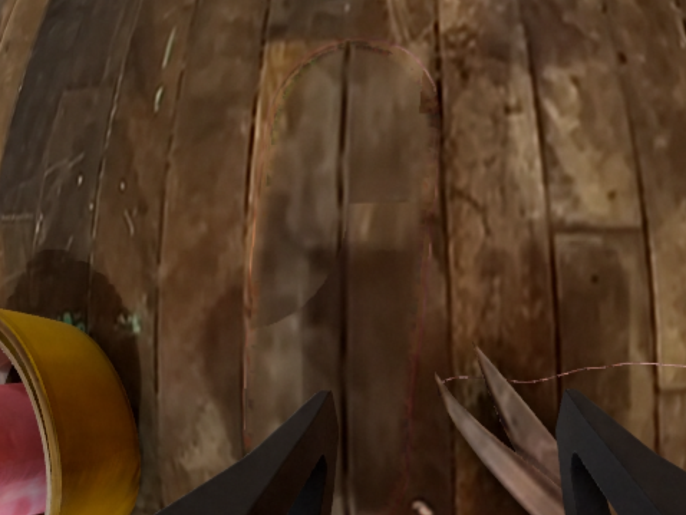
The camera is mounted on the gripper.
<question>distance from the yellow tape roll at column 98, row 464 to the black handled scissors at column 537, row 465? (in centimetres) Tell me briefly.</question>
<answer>That's roughly 14.3 centimetres.</answer>
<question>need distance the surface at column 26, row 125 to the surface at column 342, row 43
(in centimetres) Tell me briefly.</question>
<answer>16.2 centimetres</answer>
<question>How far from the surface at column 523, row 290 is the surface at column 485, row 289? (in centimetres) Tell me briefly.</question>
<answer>About 1.2 centimetres.</answer>
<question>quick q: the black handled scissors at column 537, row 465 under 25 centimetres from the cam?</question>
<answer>yes</answer>
